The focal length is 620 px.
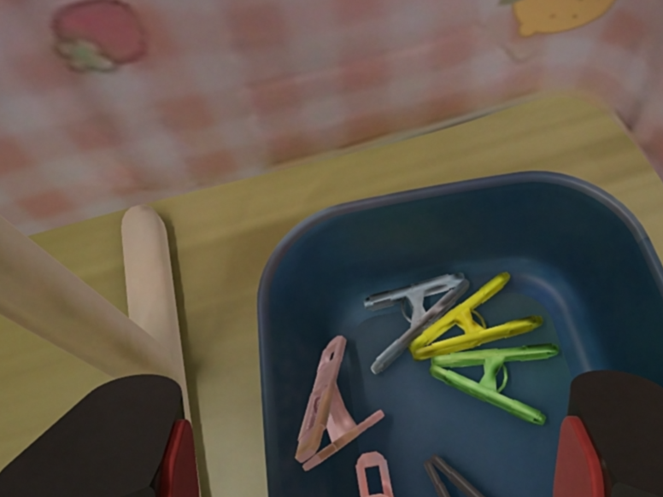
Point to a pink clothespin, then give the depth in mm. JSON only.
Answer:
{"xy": [327, 395], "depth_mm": 264}

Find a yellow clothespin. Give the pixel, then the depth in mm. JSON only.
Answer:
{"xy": [461, 319], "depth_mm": 303}

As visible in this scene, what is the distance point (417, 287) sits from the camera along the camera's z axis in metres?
0.312

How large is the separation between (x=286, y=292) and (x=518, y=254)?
0.399ft

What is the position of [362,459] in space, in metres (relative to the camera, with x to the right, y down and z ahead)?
(0.015, 0.098, 0.286)

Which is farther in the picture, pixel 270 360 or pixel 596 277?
pixel 596 277

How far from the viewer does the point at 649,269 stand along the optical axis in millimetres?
251

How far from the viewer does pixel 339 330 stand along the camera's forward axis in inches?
12.68

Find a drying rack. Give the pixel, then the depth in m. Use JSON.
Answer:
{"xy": [75, 314], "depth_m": 0.220}

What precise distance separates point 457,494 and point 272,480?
0.096 metres

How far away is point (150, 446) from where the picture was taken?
0.469 feet

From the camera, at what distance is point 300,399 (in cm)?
27.6

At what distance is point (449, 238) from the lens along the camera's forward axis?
305mm

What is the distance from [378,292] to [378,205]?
0.063 metres

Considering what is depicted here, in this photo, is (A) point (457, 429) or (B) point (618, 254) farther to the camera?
(A) point (457, 429)

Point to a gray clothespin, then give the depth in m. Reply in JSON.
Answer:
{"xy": [381, 362], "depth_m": 0.296}

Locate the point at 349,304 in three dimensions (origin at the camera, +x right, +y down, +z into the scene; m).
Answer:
(0.010, 0.029, 0.326)

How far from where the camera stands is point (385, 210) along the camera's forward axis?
0.931 feet

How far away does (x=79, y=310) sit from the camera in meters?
0.223

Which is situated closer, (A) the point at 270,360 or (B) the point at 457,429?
(A) the point at 270,360

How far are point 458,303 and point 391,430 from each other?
0.074m

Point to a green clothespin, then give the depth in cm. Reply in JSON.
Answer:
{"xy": [518, 410], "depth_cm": 27.9}
